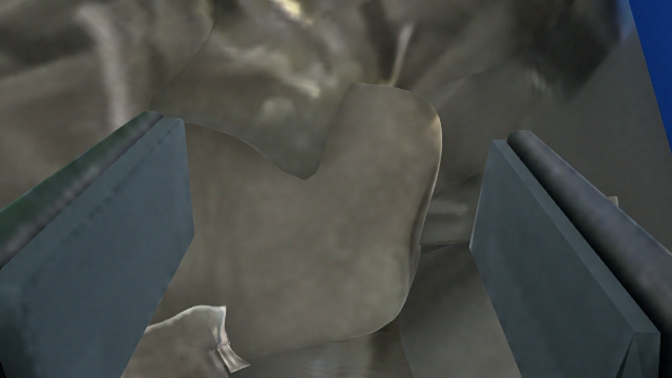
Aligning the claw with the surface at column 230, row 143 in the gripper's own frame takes 6 centimetres to the left and 6 centimetres down.
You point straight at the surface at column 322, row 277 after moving 1 centimetre to the left and 13 centimetres down.
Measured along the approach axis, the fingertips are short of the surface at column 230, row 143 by 18 centimetres.
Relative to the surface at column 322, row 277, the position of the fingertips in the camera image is higher.
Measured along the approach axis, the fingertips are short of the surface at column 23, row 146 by 15 centimetres.
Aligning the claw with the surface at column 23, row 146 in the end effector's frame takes 16 centimetres to the left and 6 centimetres down.
